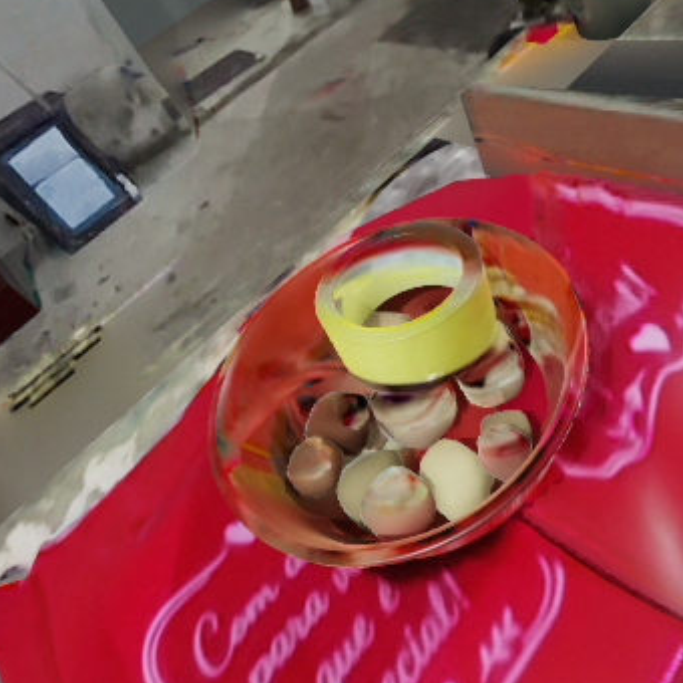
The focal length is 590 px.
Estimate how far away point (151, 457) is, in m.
0.472
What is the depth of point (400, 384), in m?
0.329
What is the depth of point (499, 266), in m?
0.367
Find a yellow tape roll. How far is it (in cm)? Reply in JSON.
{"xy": [354, 290], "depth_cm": 37.0}
